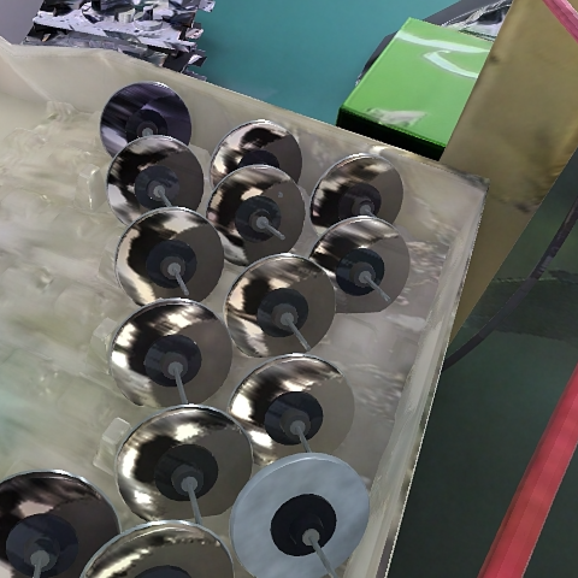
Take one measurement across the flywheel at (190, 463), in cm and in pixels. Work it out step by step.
Physical size ≈ 3.9 cm
Opposite edges: (115, 459), (252, 468)
Size in pixels = sqrt((252 - 115)^2 + (468 - 459)^2) = 137 px
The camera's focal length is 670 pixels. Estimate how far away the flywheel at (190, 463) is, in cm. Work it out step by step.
Distance = focal length * physical size / size in pixels = 670 * 3.9 / 137 = 19.1 cm
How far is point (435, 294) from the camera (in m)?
0.250
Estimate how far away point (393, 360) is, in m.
0.232
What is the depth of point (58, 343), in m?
0.226
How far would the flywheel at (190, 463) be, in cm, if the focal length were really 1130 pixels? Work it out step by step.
Distance = focal length * physical size / size in pixels = 1130 * 3.9 / 137 = 32.2 cm
